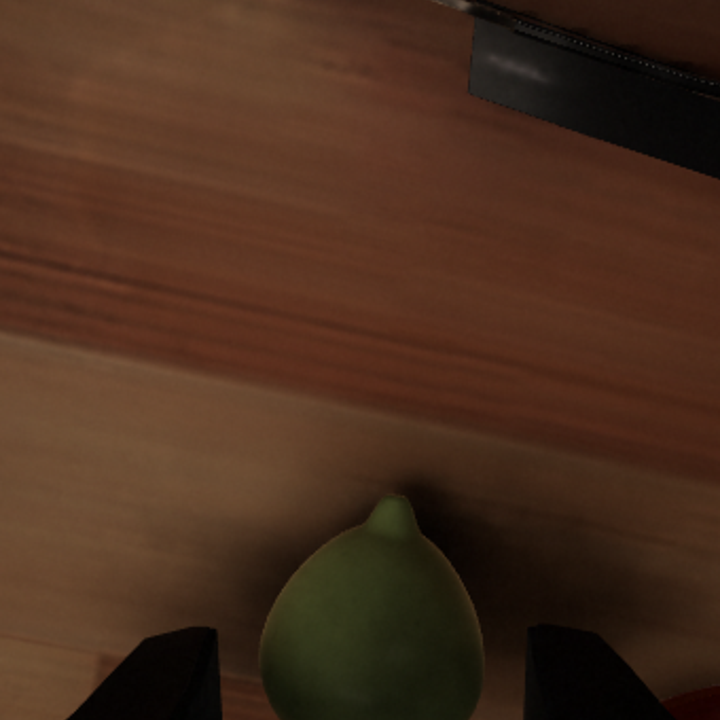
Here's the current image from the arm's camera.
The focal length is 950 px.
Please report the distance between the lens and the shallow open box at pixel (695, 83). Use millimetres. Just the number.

114

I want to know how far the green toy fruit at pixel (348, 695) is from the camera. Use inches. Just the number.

5.2

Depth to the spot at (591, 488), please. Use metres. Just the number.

0.159

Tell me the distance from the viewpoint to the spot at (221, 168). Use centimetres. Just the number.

14.1

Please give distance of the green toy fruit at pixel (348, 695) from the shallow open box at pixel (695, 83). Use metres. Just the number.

0.092

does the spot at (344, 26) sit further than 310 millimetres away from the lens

no

